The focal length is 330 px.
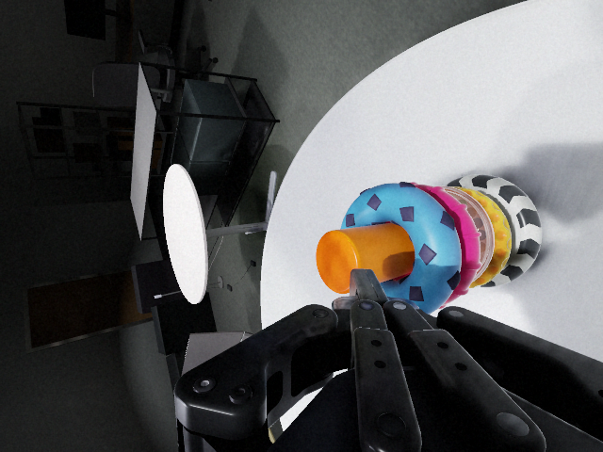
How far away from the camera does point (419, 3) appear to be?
1483mm

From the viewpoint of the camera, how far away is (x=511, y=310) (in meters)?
0.305

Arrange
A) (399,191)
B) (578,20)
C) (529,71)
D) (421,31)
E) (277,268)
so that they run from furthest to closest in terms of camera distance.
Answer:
1. (421,31)
2. (277,268)
3. (529,71)
4. (578,20)
5. (399,191)

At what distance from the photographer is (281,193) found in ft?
1.998

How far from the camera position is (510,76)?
0.281m

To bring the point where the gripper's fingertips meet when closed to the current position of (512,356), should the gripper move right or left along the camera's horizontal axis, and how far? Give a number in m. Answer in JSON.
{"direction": "right", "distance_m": 0.035}

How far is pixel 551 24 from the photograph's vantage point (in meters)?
0.254

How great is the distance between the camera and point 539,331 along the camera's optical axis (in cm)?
28.8

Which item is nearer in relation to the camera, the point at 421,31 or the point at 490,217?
the point at 490,217

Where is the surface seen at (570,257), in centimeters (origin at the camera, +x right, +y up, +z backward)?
(21.6, -2.5, -26.3)

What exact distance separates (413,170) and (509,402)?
326 millimetres

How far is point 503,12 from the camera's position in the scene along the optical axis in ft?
0.915

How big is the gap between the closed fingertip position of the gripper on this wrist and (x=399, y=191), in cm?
7.7

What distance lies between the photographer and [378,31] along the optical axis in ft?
5.534

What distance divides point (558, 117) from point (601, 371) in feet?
0.796

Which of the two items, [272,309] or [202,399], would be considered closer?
[202,399]

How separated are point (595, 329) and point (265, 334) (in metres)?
0.289

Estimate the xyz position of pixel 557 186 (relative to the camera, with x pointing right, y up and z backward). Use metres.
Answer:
(0.206, 0.032, -0.264)

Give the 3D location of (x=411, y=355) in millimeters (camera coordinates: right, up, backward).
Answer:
(33, -39, -99)

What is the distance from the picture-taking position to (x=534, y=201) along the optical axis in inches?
10.95

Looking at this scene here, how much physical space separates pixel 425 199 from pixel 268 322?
587 millimetres

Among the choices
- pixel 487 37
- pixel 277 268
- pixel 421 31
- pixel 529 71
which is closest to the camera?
pixel 529 71

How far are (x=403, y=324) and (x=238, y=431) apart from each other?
0.061 m

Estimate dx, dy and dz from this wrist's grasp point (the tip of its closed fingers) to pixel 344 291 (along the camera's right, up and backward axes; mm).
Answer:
(-4, -9, -31)

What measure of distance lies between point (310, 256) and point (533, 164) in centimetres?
35.1

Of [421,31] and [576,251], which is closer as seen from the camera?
[576,251]

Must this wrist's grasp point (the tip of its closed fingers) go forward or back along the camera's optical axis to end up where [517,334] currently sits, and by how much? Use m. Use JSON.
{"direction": "back", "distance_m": 0.064}
